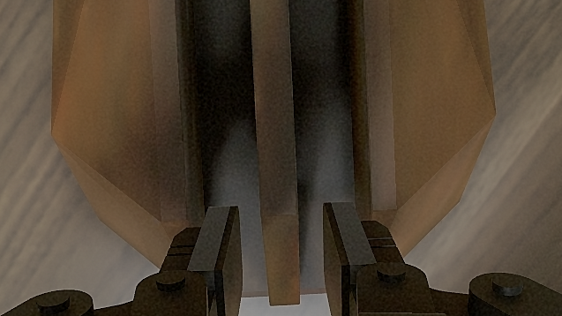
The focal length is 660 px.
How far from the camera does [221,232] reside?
0.449 feet

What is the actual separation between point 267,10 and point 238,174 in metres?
0.059

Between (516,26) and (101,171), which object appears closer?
(101,171)

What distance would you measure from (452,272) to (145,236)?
0.102 m

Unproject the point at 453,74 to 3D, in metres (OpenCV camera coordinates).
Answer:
(0.047, -0.023, 0.178)

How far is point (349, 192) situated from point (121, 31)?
85 mm

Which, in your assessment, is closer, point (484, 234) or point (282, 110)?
point (282, 110)

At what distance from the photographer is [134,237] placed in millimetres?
204

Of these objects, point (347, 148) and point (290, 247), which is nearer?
point (290, 247)

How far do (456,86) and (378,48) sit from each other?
2.5cm

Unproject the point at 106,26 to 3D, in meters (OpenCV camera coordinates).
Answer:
(-0.046, -0.035, 0.176)

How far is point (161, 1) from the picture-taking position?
6.74 inches

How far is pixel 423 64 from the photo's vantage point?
0.175 meters

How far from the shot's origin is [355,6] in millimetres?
187

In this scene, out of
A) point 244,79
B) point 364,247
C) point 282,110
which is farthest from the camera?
point 244,79

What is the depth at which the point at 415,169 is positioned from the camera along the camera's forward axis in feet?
0.572

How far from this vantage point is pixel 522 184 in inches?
8.62

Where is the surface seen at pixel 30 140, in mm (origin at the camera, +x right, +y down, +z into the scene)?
(-82, -6, 219)

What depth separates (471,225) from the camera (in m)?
0.219

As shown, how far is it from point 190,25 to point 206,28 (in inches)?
0.43

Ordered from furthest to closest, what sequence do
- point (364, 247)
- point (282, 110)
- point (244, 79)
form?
1. point (244, 79)
2. point (282, 110)
3. point (364, 247)

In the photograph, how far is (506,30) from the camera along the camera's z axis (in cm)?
21.8

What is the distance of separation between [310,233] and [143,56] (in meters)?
0.077
